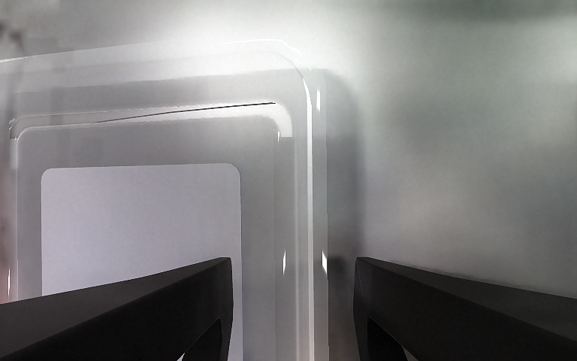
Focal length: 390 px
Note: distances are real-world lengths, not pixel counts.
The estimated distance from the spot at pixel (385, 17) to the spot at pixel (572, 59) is 0.042 m.
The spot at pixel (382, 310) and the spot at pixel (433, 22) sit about 0.068 m from each other.
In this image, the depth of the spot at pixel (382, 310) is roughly 0.061 m.
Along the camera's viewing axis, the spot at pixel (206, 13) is 0.106 m out.
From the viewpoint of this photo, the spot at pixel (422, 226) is 0.094 m away.
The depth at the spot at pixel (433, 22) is 0.092 m.
